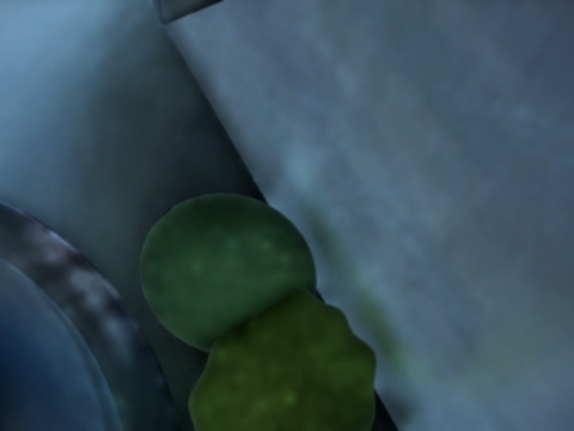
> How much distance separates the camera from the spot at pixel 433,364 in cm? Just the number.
15.0
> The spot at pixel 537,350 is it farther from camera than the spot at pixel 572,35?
Yep
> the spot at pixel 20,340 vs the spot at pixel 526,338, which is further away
spot at pixel 20,340
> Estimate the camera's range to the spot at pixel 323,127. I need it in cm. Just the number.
14.8
